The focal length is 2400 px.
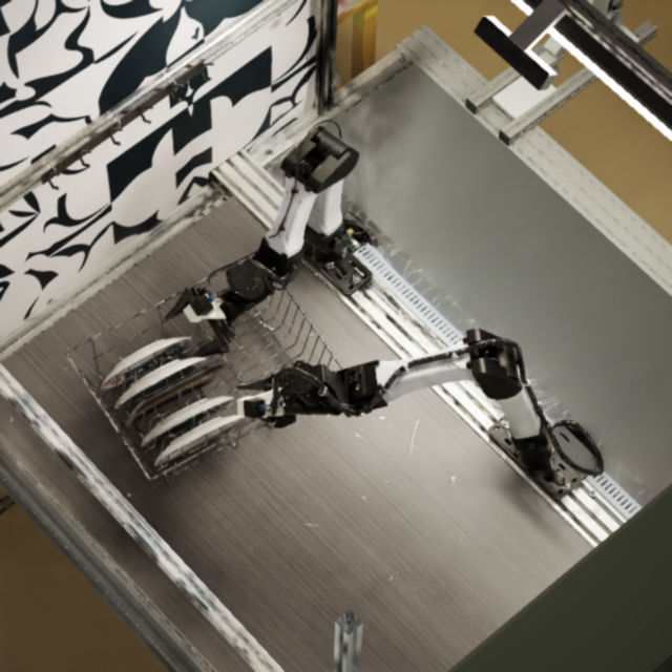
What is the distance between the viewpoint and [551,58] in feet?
16.425

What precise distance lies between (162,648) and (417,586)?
1.644ft

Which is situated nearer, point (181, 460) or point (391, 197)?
point (181, 460)

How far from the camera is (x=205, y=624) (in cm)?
453.1

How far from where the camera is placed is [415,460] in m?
4.711

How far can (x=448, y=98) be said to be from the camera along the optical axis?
5142 mm

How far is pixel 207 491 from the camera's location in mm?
4670

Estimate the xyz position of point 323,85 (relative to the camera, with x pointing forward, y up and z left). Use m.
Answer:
(5.021, 0.524, 0.025)

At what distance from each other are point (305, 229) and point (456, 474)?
1.885 feet

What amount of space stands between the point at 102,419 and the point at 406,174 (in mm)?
845

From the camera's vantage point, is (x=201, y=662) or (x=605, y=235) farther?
(x=605, y=235)

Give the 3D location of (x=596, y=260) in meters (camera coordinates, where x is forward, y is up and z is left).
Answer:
(4.943, 0.155, -0.537)

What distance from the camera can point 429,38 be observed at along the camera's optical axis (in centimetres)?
523.7

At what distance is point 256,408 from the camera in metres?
4.358

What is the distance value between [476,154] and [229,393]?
779 mm

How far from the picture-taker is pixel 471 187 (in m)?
5.029

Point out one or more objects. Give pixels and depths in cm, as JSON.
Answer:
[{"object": "white plate", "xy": [204, 429], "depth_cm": 453.3}, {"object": "black rectangular plate", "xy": [213, 371], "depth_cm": 455.6}]

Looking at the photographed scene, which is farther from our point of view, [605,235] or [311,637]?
[605,235]
